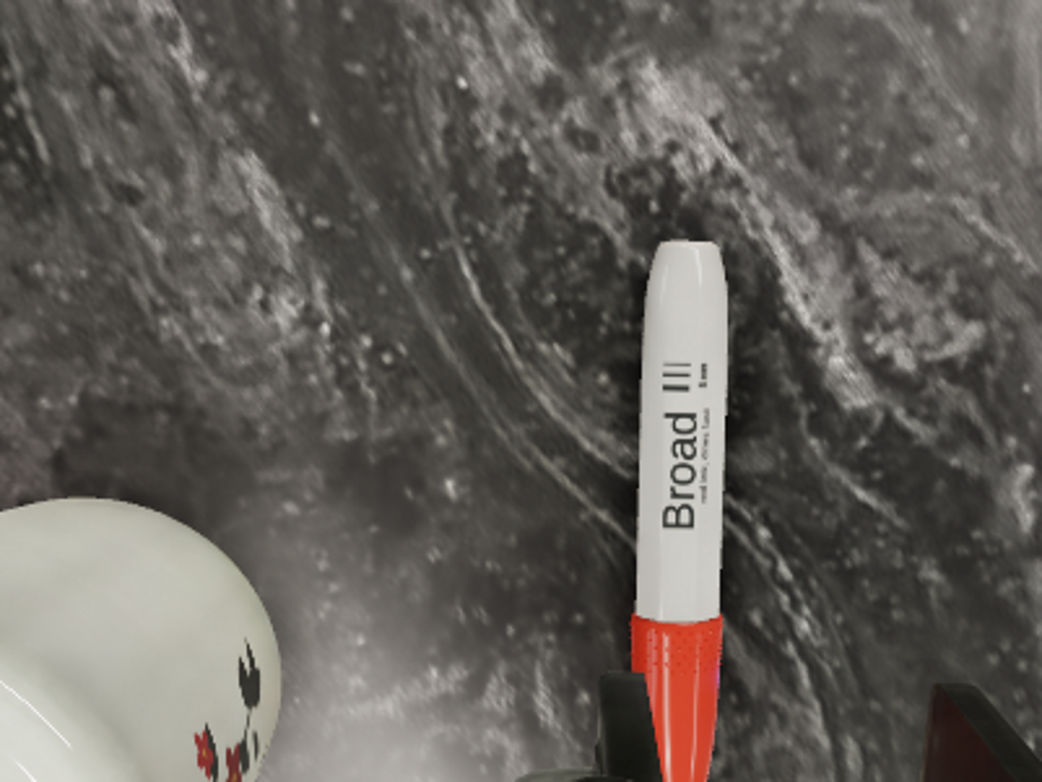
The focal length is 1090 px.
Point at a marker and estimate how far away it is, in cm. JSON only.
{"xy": [669, 341], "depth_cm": 24.6}
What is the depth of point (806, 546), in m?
0.27
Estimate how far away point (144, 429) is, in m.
0.26
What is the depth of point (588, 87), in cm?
24.8
